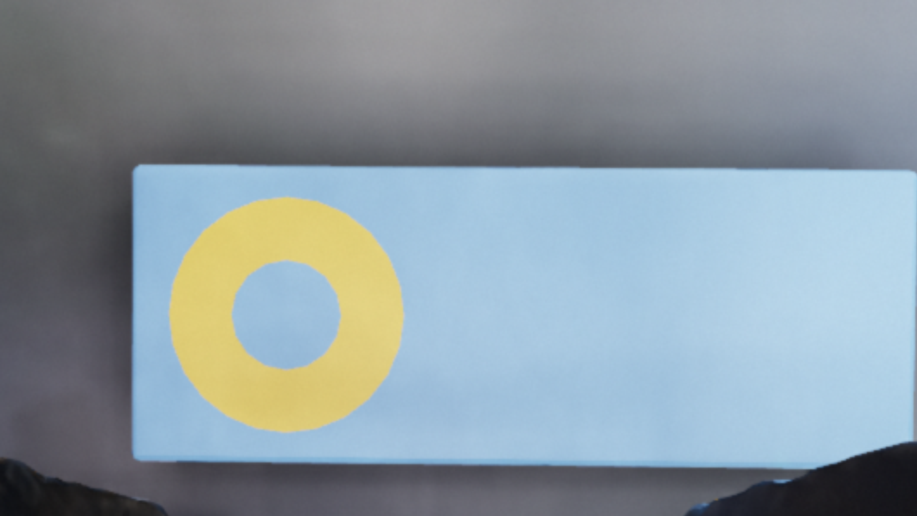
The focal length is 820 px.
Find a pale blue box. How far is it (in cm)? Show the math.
Pixel: (758, 322)
Edge pixels: (133, 312), (915, 320)
Apparent span = sqrt((915 - 133)**2 + (320 - 312)**2) = 782 px
True span ~ 10.9 cm
Distance from the camera = focal length * true span / apparent span = 820 * 10.9 / 782 = 11.4 cm
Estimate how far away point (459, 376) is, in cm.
11.5
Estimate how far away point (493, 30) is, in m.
0.131
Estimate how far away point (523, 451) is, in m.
0.115
